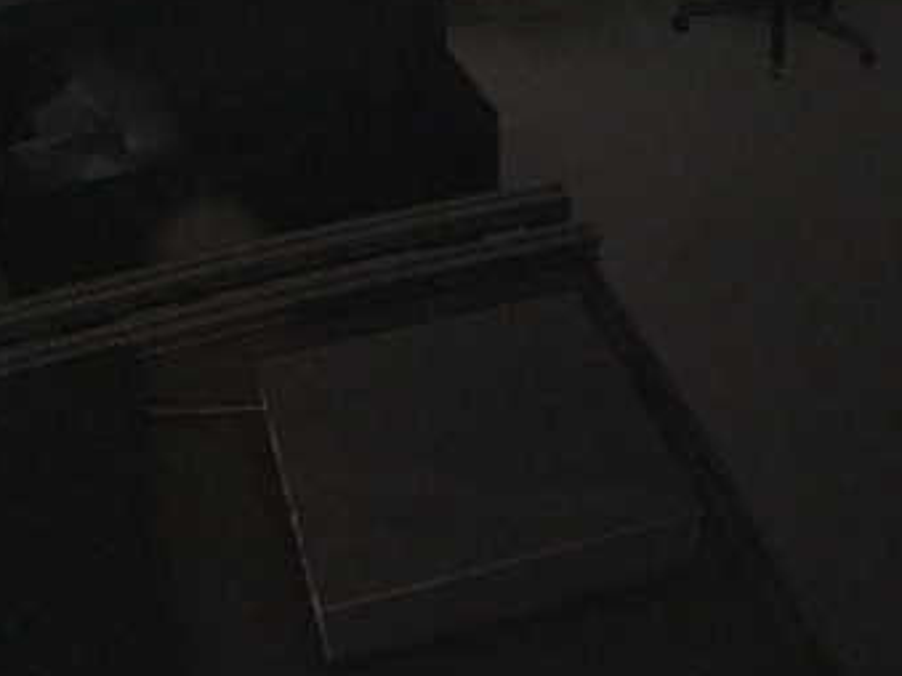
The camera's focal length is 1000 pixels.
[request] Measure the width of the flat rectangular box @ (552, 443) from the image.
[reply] 259 mm
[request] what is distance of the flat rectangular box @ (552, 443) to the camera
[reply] 672 mm
